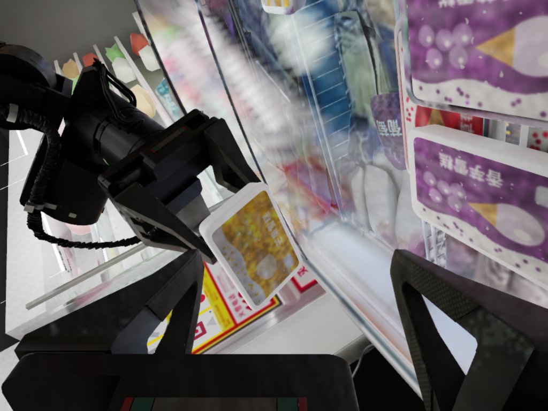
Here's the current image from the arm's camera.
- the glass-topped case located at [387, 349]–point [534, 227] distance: 20.7 inches
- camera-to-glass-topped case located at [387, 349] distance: 23.9 inches
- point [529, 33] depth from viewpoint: 4.6 inches
